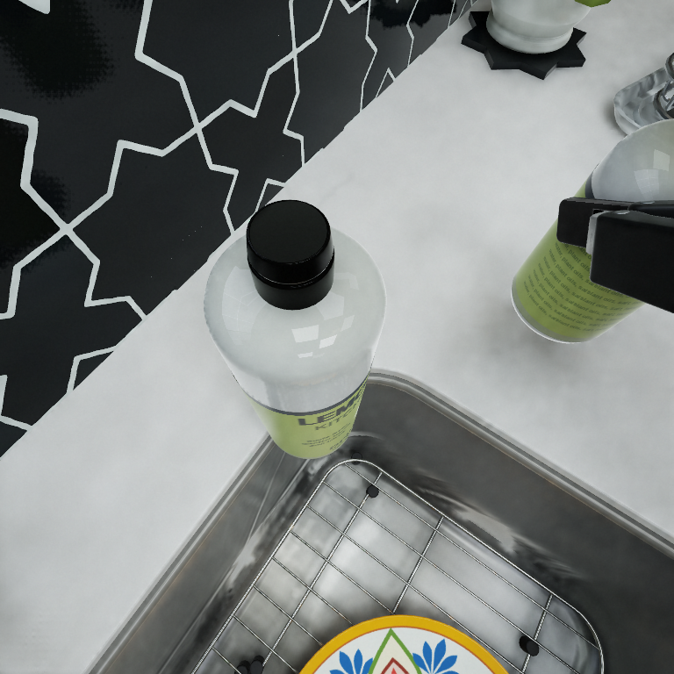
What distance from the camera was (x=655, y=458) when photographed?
27.3cm

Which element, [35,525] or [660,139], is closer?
[660,139]

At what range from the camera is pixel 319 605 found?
1.460 feet

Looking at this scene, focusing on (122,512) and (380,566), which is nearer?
(122,512)

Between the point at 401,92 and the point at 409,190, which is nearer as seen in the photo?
the point at 409,190

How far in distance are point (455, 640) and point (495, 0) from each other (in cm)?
70.7

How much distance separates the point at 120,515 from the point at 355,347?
22.4 centimetres

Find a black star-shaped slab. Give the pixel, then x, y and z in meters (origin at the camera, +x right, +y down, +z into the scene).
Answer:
[482,40], at (0.182, -0.371, 0.485)

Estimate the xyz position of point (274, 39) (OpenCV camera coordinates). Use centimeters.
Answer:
(-4.4, -20.8, 27.0)

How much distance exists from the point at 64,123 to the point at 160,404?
179mm

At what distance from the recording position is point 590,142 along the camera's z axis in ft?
1.373

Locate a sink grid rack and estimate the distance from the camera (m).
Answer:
(252, 668), 0.397 m

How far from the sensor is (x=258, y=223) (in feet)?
0.334

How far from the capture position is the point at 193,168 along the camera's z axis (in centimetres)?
26.9

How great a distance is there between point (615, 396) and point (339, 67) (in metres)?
0.362

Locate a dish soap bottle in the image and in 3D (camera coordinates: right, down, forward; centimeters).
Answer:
[291,392], at (-1.5, 1.8, 12.6)

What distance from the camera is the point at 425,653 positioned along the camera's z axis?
39.6 centimetres

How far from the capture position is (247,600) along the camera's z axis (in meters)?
0.443

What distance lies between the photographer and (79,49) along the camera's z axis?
176mm

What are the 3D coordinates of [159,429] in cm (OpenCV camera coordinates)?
(-12.5, 6.5, 27.3)
